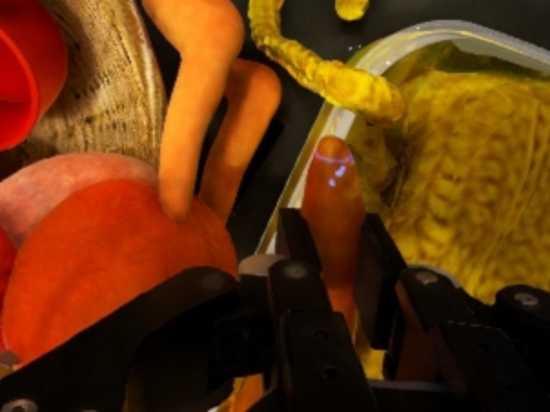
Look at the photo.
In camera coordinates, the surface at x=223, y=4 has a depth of 17.0 cm.
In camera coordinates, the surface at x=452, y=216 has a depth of 19.3 cm.
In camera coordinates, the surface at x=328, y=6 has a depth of 23.1 cm.
